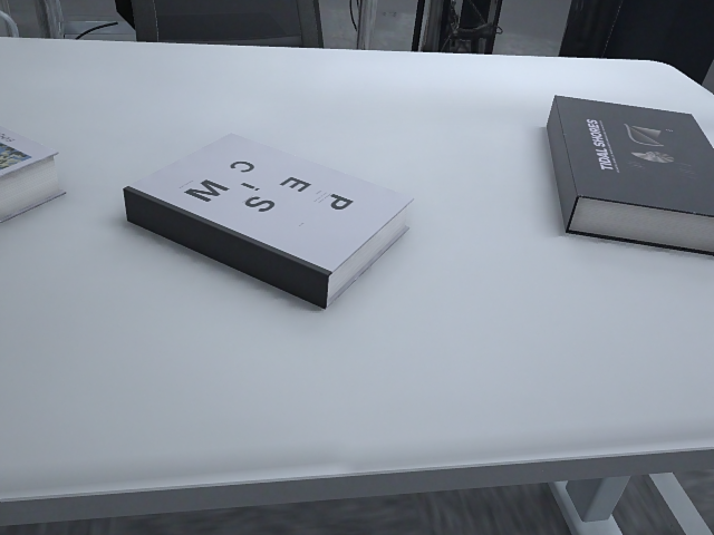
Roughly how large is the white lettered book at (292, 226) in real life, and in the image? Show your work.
True size ≈ 22.5 cm
Edge pixels: (148, 175), (379, 257)
Size in the image = √((379 - 148)² + (257 - 175)²) = 245 px
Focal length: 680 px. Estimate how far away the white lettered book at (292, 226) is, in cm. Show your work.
Distance from the camera = focal length × true size / size in the image = 680 × 22.5 / 245 = 62.4 cm
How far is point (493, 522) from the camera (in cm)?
121.5
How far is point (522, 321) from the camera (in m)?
0.55
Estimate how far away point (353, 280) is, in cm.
57.3
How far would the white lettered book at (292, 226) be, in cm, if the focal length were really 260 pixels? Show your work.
Distance from the camera = focal length × true size / size in the image = 260 × 22.5 / 245 = 23.9 cm
